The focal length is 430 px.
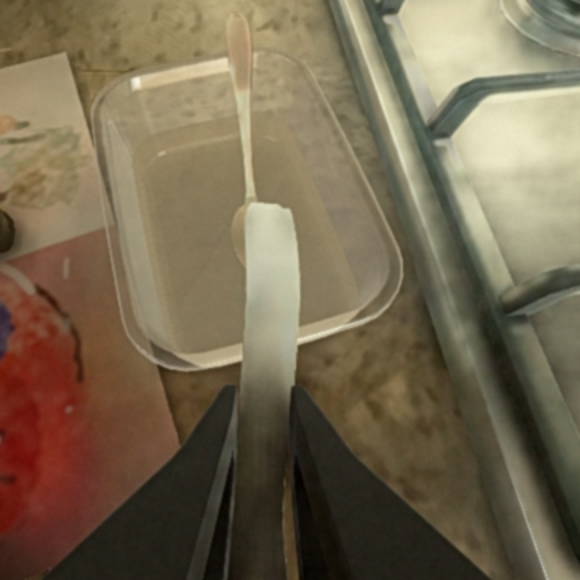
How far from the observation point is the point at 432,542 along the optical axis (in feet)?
0.18

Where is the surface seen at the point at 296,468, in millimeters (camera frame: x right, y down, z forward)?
(1, 39, 98)

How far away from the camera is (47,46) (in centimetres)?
28.3

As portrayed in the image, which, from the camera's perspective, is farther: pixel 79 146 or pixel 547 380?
pixel 79 146

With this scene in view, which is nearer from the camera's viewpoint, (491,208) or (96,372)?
(96,372)

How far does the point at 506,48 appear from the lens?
0.974 ft

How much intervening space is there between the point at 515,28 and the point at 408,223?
0.19 metres

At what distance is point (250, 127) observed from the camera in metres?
0.21

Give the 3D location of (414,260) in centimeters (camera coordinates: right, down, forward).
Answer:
(6.2, -1.5, 22.8)

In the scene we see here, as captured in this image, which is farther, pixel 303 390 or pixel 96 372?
pixel 96 372

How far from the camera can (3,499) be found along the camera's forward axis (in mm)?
172

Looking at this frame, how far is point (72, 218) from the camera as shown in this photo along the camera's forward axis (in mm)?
224

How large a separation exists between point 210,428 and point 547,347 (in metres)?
0.19

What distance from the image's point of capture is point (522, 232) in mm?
237

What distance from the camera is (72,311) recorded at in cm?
20.4

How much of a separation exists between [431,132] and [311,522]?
208 mm

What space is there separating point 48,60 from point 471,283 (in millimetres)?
297
